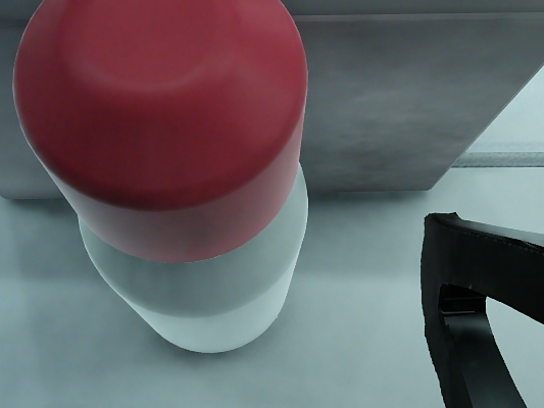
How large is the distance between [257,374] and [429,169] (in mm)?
100

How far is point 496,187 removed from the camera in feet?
0.871

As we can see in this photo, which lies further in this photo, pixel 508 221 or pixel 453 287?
pixel 508 221

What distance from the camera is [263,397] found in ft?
0.770

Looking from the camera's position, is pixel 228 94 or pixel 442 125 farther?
pixel 442 125

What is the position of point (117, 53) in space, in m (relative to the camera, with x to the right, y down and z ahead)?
(-0.022, -0.022, 0.090)

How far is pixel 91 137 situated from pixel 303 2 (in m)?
0.066

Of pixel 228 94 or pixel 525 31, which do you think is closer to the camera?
pixel 228 94

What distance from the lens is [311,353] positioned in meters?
0.240

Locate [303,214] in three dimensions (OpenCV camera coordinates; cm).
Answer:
(0.8, 0.3, 15.8)

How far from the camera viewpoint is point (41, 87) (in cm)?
9.3

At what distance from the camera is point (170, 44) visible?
91mm

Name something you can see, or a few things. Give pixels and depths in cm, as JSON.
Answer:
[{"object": "bottle", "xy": [227, 211], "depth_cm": 10.3}]

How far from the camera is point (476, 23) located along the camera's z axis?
0.463 feet

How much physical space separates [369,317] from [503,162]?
0.292 feet

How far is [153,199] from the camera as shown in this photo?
0.093 meters

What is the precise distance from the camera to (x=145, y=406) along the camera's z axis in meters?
0.232

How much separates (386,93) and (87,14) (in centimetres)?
10.0
